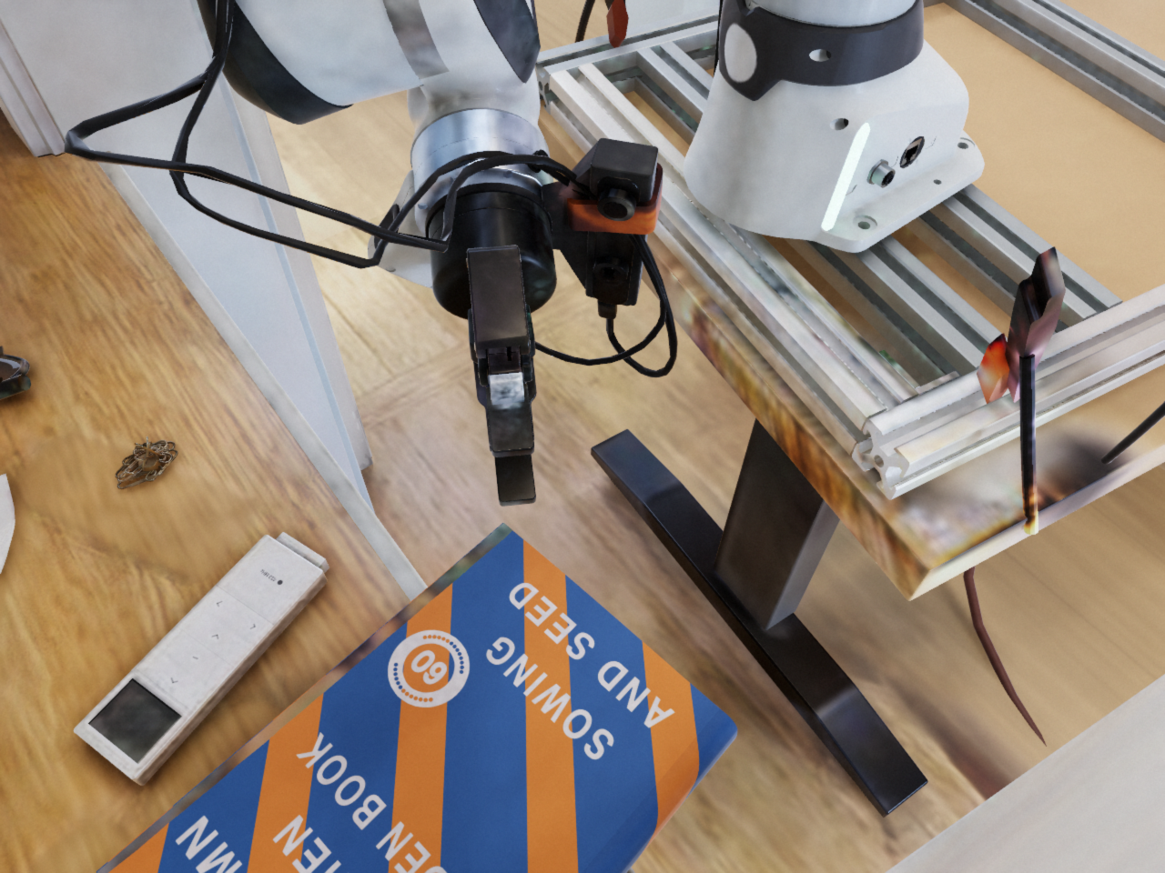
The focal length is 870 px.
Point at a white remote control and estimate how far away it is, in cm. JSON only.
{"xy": [136, 735], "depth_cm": 41.1}
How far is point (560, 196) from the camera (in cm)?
51.5
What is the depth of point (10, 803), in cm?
40.6
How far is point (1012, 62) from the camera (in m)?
0.841
